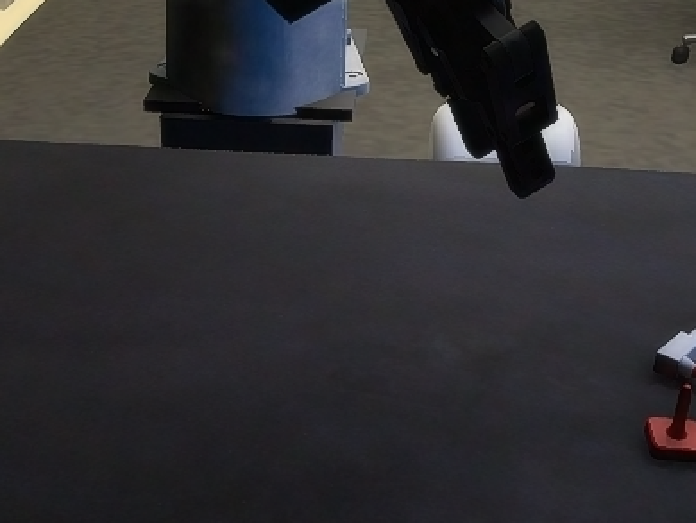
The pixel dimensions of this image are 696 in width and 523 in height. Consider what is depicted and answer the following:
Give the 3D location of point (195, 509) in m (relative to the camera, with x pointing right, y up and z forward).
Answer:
(-0.069, -0.113, 0.516)

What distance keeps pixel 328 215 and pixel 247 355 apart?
173 millimetres

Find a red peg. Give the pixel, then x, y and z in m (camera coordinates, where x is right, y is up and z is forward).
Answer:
(671, 441), at (0.155, -0.087, 0.561)

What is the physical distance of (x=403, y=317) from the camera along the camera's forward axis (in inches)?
26.14

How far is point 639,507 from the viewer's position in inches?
20.90

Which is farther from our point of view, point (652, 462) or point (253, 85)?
point (253, 85)

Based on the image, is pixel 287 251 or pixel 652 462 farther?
pixel 287 251

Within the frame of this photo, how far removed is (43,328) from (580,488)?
0.306m

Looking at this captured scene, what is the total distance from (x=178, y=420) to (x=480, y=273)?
9.03 inches

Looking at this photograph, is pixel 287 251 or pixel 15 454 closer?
pixel 15 454

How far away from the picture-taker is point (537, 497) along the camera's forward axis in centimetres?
53.4

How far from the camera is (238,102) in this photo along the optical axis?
0.907 metres

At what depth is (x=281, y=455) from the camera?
552 millimetres

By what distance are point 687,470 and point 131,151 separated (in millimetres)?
477

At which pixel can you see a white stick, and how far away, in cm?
(666, 357), 61.7 cm

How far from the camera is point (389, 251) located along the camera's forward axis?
2.400 feet

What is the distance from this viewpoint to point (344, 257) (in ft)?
2.374

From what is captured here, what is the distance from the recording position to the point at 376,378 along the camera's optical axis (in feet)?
2.003

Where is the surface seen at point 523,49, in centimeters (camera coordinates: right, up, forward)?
(7.1, 8.7, 47.5)
